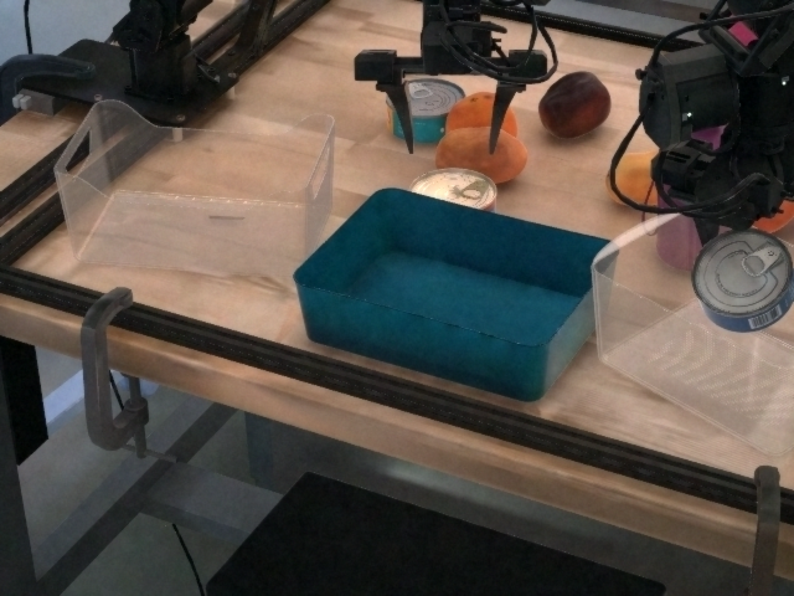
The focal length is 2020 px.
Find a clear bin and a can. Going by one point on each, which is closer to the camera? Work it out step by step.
Clear bin: pixel (145, 216), depth ~ 190.5 cm
Can: pixel (737, 299), depth ~ 169.9 cm
Depths: 169.9 < 190.5
Closer to the camera: can
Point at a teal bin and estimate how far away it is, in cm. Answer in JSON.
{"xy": [511, 276], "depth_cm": 190.9}
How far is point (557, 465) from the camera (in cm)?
168.2
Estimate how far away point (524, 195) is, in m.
2.04
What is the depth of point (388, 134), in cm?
215.6
